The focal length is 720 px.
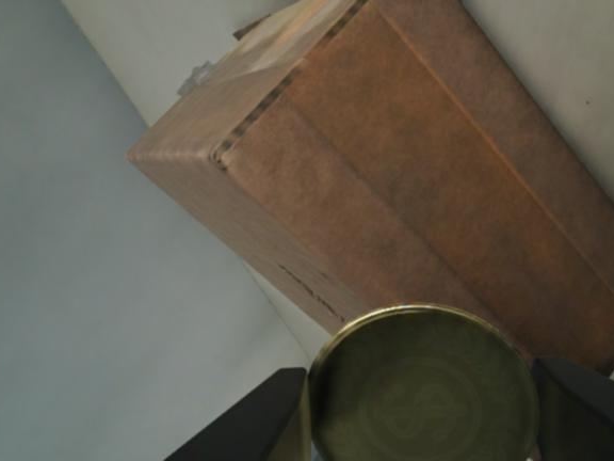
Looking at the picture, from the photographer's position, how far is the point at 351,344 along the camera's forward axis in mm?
101

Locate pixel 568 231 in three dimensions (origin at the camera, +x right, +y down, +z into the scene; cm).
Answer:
(10.6, 0.0, 28.9)

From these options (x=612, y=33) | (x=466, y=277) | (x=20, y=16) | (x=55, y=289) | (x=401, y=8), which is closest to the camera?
(x=612, y=33)

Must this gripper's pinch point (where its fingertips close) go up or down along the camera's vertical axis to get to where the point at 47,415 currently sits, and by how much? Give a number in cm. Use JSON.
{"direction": "down", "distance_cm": 22.3}

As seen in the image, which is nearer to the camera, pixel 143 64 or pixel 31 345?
pixel 143 64

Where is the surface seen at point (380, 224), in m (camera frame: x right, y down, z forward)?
(0.026, -0.002, 0.250)

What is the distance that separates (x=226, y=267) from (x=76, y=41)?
58.0 cm

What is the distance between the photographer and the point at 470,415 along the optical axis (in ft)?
0.33

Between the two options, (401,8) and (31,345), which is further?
(31,345)

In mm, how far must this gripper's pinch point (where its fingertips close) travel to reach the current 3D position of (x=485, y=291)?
174

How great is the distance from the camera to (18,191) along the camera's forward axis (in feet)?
2.29

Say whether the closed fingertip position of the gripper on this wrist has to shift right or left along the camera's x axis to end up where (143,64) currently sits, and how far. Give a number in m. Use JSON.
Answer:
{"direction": "left", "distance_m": 0.154}

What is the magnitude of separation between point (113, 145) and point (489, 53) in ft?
1.91

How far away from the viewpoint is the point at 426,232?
0.26 meters

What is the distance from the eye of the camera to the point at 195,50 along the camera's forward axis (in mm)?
492

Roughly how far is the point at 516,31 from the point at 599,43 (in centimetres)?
3.2

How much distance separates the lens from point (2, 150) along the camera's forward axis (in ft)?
2.14

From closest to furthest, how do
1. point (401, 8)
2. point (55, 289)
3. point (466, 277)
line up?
point (401, 8) < point (466, 277) < point (55, 289)

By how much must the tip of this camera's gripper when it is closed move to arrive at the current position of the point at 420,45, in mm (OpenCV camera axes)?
(24, -90, 144)

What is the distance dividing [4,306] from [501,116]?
655 millimetres

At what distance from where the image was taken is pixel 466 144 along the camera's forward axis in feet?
0.86

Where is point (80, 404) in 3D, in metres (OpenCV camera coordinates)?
(-0.322, 0.248, 1.031)

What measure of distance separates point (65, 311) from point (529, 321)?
0.70 meters

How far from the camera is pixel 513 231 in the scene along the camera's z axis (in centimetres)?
27.6

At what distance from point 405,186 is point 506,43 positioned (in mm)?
66

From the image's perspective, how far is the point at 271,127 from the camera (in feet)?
0.75

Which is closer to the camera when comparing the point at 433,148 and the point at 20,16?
the point at 433,148
